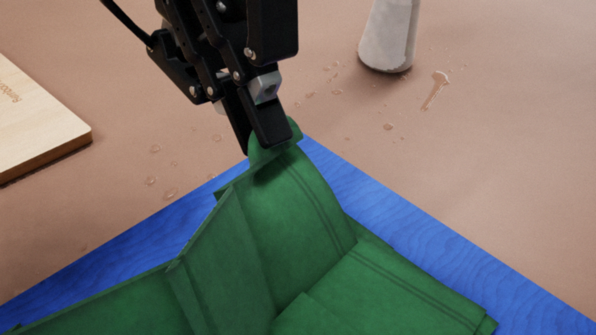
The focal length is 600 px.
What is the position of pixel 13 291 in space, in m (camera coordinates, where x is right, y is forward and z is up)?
(-0.217, 0.459, -0.094)

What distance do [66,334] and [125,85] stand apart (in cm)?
46.2

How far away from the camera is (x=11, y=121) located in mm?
580

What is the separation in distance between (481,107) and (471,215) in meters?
0.18

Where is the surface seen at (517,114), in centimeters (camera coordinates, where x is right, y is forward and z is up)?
(25.4, 70.1, 6.2)

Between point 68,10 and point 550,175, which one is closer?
point 550,175

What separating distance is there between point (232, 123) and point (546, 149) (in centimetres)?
43.4

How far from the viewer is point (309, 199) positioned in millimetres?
355

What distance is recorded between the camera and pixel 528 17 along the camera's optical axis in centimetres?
89.0

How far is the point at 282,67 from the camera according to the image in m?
0.73

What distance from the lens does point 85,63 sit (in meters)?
0.69

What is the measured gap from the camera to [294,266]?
339mm

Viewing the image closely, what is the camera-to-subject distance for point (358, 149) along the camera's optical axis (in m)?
0.62

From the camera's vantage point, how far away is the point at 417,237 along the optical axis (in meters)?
0.39

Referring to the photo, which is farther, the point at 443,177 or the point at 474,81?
the point at 474,81

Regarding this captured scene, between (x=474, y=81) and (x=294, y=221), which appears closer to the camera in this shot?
(x=294, y=221)

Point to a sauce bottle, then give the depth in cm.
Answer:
(389, 35), 70.7 cm

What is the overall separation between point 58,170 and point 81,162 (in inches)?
0.87
